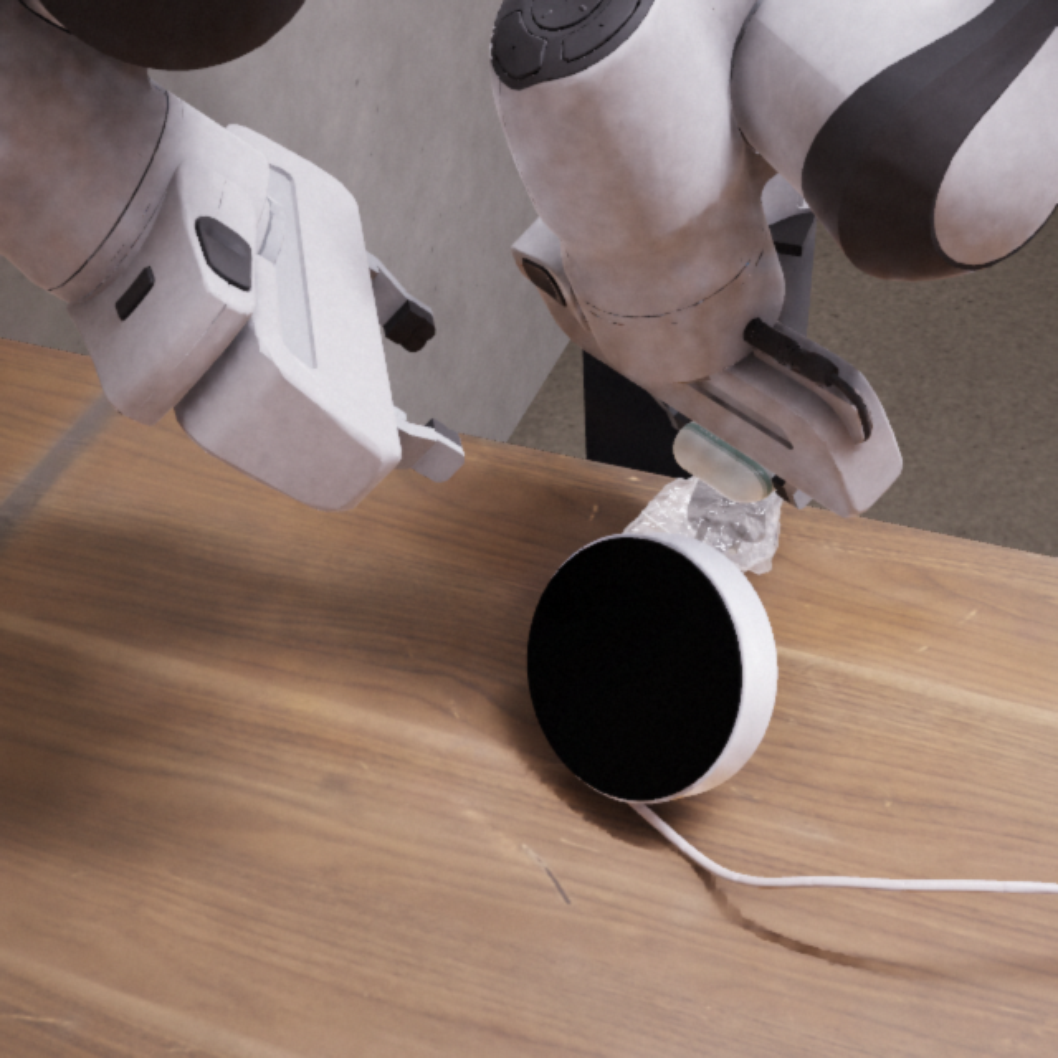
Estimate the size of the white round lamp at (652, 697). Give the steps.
True size: about 11.9 cm
Edge pixels: (652, 532), (652, 803)
Size in pixels = 803 - 532 = 271 px
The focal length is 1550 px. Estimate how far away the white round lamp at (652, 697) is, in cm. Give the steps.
Distance = focal length * true size / size in pixels = 1550 * 11.9 / 271 = 68.1 cm
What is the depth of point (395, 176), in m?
1.759
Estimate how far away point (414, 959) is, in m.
0.661
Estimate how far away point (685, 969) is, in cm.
65.1
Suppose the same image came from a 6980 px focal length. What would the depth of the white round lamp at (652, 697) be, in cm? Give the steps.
Distance = focal length * true size / size in pixels = 6980 * 11.9 / 271 = 306.5 cm
